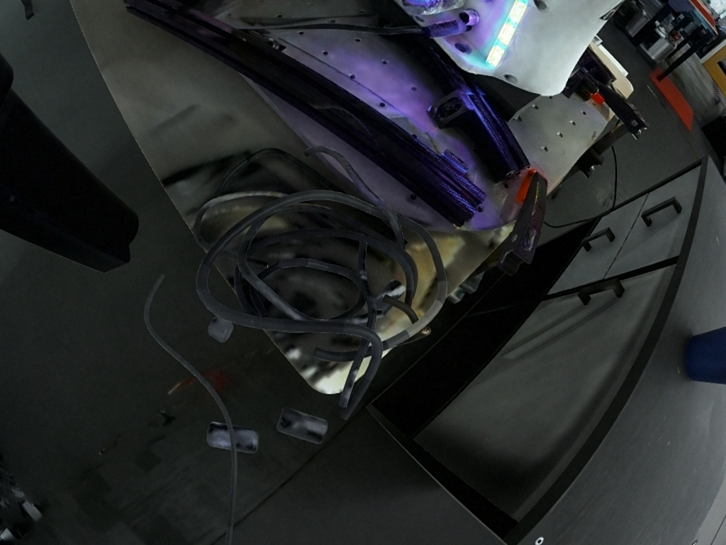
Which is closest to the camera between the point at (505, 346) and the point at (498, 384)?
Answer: point at (498, 384)
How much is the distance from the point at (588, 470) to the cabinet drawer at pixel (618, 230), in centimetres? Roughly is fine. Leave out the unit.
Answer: 55
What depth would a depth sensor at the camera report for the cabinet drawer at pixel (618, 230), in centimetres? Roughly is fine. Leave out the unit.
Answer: 56
